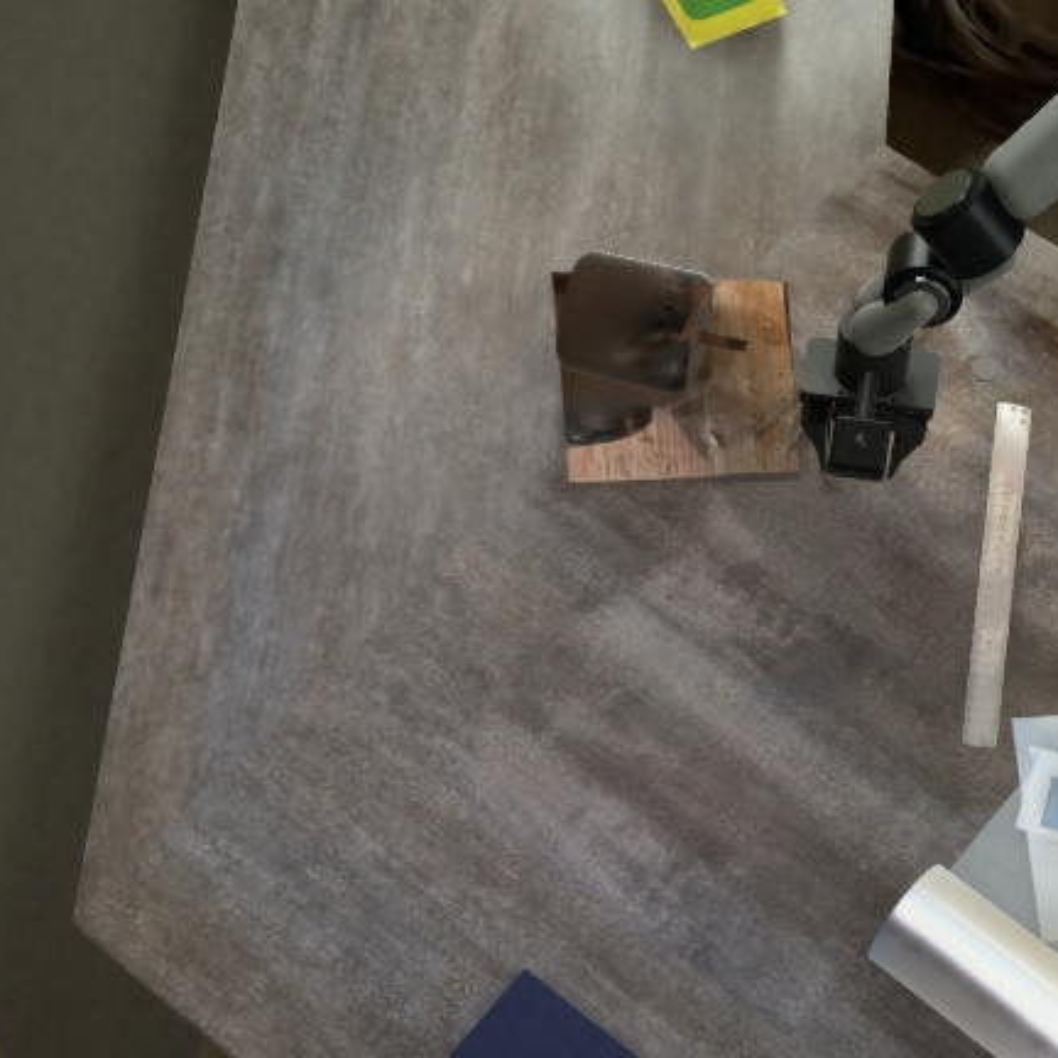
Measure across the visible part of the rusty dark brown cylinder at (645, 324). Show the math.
True span ~ 15.3 cm
Edge pixels: (561, 306), (746, 346)
Span in the image = sqrt((746 - 561)**2 + (346 - 306)**2) = 189 px
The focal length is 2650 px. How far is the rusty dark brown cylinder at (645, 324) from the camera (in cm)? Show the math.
Depth = focal length * true span / span in the image = 2650 * 15.3 / 189 = 214.5 cm
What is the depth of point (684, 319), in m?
2.091
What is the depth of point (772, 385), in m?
2.169
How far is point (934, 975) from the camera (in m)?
1.852
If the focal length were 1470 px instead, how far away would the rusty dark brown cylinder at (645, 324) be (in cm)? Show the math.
Depth = focal length * true span / span in the image = 1470 * 15.3 / 189 = 119.0 cm
